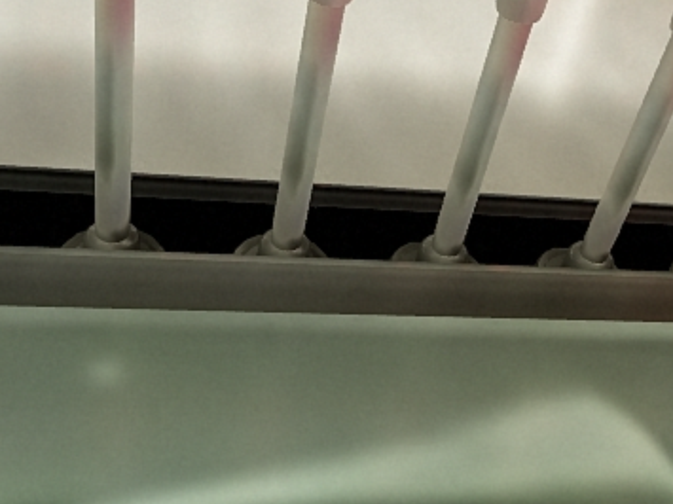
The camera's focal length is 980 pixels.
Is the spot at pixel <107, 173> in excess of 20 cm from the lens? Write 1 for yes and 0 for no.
1
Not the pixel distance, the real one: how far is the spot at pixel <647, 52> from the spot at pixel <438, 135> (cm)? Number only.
13.5
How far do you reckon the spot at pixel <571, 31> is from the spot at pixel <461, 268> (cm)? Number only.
19.2
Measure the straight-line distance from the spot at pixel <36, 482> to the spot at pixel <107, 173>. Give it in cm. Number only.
8.4
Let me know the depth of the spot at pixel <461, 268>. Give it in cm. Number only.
29.4
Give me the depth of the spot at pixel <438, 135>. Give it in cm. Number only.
36.2
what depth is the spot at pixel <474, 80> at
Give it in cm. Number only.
39.4
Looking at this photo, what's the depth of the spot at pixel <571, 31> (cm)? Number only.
43.7
